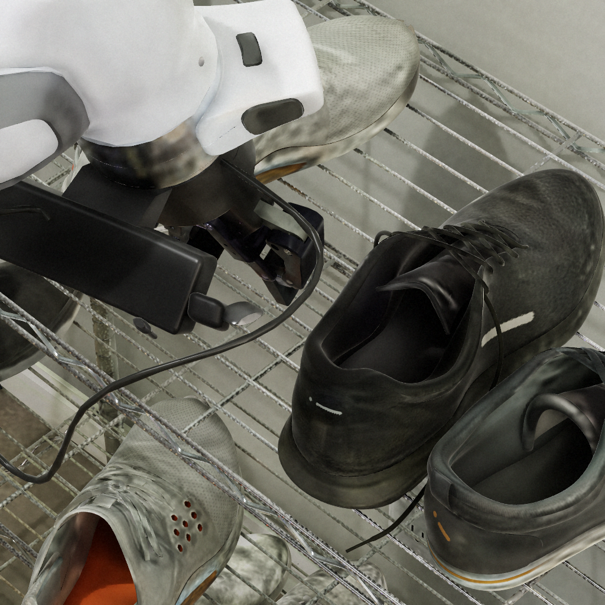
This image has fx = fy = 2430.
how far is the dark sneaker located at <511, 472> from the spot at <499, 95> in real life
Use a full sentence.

A straight line from the spot at <499, 95> to the dark sneaker located at <511, 472> would be 38 centimetres long.

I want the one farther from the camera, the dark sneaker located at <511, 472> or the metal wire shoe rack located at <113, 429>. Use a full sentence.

Depth comparison of the dark sneaker located at <511, 472> and the metal wire shoe rack located at <113, 429>: the farther is the metal wire shoe rack.

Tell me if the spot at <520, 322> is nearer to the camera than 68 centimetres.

No.

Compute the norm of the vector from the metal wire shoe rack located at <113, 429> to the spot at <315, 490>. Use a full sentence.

The direct distance between the metal wire shoe rack located at <113, 429> and the spot at <315, 490> works out to 108 centimetres.

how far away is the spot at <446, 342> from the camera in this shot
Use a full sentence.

From the lens, the spot at <446, 342> is about 158 centimetres away.

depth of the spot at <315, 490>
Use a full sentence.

The spot at <315, 490> is at a depth of 150 centimetres.

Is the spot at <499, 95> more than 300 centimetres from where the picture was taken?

No.

